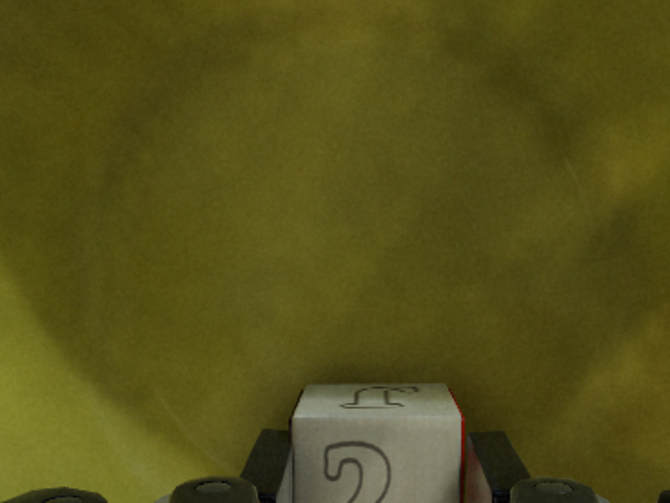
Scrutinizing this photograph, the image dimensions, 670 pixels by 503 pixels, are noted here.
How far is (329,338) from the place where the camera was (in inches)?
7.01

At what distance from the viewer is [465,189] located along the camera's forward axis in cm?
17.5

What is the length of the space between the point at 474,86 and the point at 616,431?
77 mm

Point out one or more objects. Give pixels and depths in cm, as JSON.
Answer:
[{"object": "white block", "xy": [374, 440], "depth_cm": 14.7}]

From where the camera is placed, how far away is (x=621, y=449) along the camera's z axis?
165 mm

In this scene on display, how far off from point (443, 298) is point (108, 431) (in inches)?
2.95

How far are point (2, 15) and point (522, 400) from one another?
0.122 meters

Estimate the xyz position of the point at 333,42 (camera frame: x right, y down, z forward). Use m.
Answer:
(0.000, -0.043, 0.175)

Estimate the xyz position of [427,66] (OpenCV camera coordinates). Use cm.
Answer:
(1.9, -3.8, 17.4)

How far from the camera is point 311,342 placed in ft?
0.585

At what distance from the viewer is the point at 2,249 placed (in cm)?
16.1

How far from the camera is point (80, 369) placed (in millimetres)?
175

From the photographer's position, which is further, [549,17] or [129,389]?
[129,389]

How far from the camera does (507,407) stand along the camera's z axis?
0.579 feet

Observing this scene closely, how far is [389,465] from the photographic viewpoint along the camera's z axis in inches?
5.80

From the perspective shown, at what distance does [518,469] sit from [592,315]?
55mm
